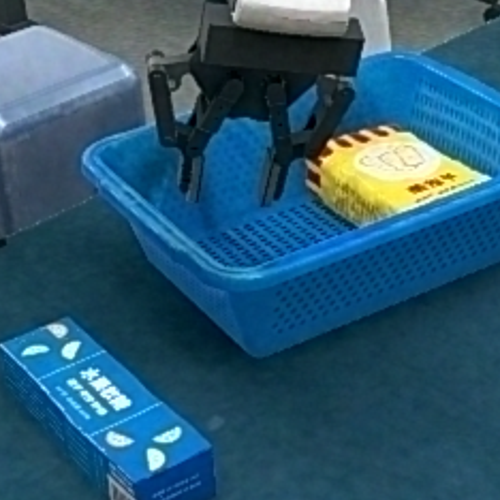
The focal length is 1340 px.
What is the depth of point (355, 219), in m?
1.164
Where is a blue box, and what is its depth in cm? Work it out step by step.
Pixel: (116, 424)
Edge pixels: (68, 459), (142, 384)
Apparent size = sqrt((142 - 68)**2 + (459 - 384)**2) = 105 px
Actual size ~ 7.3 cm
Depth = focal length * actual size / apparent size = 1340 * 7.3 / 105 = 93.2 cm
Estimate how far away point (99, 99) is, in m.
1.434
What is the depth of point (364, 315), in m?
1.066
